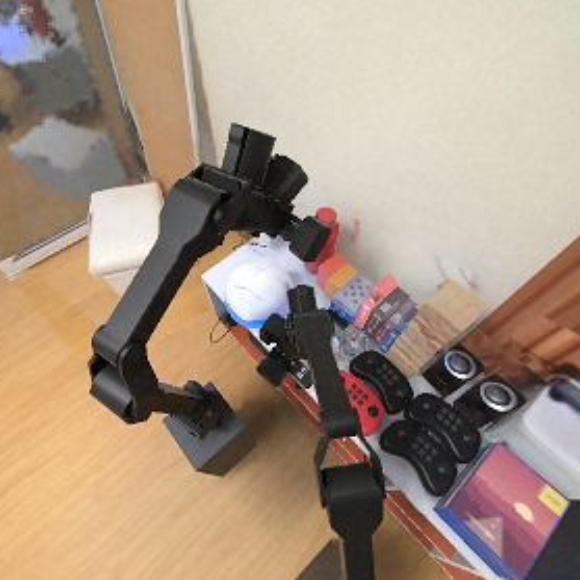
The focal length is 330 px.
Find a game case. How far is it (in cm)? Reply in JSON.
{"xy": [529, 518], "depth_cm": 57.1}
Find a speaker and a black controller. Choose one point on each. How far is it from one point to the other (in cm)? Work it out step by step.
Speaker: at (481, 410), depth: about 69.5 cm
Black controller: at (371, 368), depth: about 76.3 cm
Difference across the image: about 22.4 cm
Depth difference = 76.3 - 69.5 = 6.8 cm
Total distance = sqrt(difference across the image^2 + depth difference^2) = sqrt(22.4^2 + 6.8^2) = 23.4 cm
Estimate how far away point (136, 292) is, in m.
0.365
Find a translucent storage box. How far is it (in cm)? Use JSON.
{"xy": [545, 462], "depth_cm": 58.9}
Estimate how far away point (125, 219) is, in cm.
124.4
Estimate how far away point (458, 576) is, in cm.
78.0
